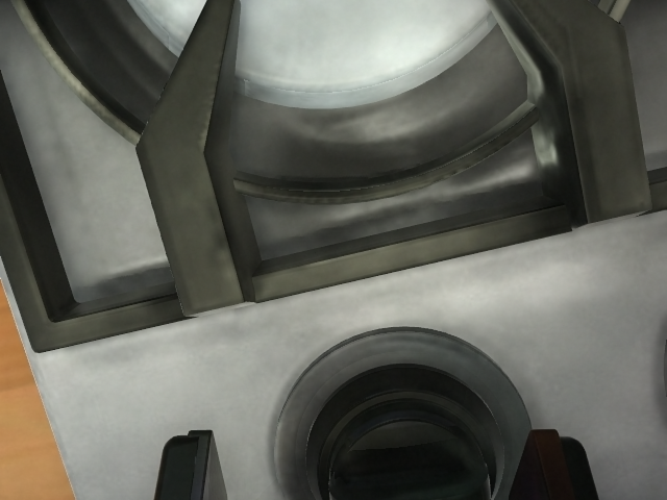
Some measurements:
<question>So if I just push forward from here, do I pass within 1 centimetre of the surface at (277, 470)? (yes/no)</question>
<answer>no</answer>
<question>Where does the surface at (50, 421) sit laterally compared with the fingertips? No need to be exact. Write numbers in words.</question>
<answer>six centimetres left</answer>
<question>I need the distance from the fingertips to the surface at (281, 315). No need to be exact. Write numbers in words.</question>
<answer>three centimetres</answer>
